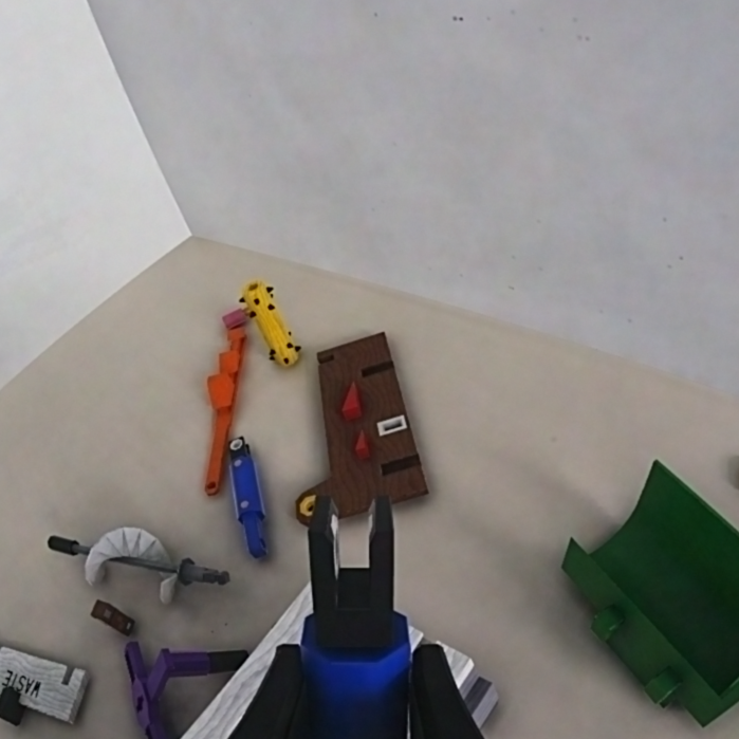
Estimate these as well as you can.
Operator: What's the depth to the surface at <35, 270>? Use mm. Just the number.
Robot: 689
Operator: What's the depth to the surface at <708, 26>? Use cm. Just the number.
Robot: 21.2
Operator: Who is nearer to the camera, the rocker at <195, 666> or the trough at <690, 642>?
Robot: trough
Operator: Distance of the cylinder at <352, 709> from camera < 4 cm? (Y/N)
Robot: N
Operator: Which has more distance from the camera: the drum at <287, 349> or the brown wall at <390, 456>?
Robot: drum
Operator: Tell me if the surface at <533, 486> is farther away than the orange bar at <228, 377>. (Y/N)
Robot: N
